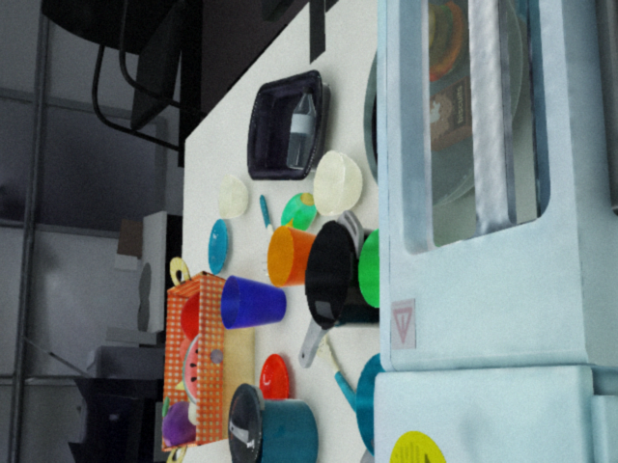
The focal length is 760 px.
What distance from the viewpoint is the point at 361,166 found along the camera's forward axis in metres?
0.948

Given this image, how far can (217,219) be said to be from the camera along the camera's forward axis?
141.8cm

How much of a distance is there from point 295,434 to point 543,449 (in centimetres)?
64.1

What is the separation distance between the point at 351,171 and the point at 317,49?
0.886 ft

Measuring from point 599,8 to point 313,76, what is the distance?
2.222 feet

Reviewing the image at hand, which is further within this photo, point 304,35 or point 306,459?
point 304,35

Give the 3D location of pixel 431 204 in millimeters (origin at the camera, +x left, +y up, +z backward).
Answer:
(-79, 18, -488)

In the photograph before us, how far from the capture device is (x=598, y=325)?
1.115 feet

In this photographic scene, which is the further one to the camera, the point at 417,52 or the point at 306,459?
the point at 306,459

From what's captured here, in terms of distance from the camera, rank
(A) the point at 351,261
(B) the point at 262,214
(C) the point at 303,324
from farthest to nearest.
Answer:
(B) the point at 262,214 > (C) the point at 303,324 > (A) the point at 351,261

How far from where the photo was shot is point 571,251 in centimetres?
34.7

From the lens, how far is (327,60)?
3.501ft

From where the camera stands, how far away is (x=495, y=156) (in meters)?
0.433

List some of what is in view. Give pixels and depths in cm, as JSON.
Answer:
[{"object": "cream bowl", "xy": [335, 169], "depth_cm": 97.6}, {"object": "pot", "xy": [323, 276], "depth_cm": 87.7}, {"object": "blue cup", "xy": [245, 309], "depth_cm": 105.8}]

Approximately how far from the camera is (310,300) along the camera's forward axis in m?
0.859

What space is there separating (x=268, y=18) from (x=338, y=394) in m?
0.657

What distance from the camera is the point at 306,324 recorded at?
3.410ft

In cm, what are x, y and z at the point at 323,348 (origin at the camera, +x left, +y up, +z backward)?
(-1.9, -15.1, -97.3)
